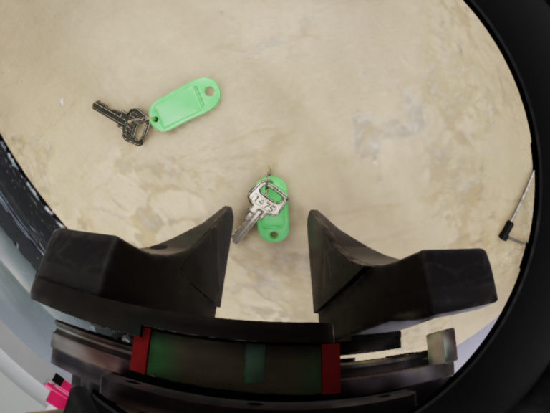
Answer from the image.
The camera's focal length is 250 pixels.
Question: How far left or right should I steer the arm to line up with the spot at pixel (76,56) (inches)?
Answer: 5.8 inches left

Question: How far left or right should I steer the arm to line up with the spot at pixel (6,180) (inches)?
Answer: 11.2 inches left

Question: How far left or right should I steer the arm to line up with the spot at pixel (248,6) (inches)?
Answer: 0.6 inches left

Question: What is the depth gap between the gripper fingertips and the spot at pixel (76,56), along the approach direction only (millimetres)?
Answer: Approx. 68 millimetres

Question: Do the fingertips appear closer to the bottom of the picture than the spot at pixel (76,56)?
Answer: Yes

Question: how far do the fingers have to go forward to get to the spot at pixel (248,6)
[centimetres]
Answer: Approx. 7.5 centimetres

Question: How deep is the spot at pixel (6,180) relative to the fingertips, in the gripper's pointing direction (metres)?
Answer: Approx. 0.016 metres

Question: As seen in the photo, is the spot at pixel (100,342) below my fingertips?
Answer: Yes

